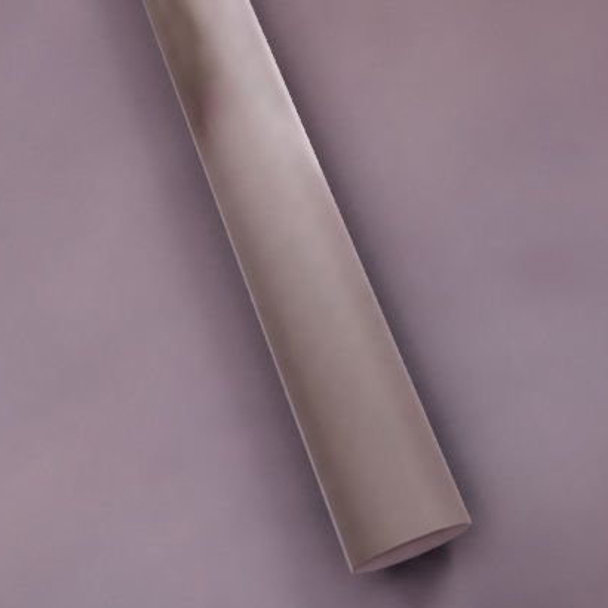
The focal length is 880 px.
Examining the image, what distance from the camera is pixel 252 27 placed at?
0.717 ft

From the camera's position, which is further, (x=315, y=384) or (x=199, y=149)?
(x=199, y=149)

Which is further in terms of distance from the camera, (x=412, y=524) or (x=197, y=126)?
(x=197, y=126)

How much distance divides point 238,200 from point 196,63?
0.039 metres

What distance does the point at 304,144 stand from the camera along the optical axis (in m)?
0.206

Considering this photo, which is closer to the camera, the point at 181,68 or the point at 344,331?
the point at 344,331

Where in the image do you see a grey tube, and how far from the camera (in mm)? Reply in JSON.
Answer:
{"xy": [276, 184], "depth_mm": 195}

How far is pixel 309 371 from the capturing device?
0.589 ft

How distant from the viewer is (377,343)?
182 mm

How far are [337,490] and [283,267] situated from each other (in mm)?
48

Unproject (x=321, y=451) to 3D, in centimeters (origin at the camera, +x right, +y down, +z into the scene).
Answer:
(0.3, 2.9, 17.6)

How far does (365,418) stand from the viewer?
173 millimetres

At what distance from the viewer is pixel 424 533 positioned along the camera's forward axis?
0.163 meters

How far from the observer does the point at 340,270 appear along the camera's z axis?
0.617 feet

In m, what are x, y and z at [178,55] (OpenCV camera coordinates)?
(-0.030, -0.060, 0.216)

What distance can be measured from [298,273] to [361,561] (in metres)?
0.059

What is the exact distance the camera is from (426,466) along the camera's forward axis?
0.560 ft

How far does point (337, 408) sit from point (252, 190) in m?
0.053
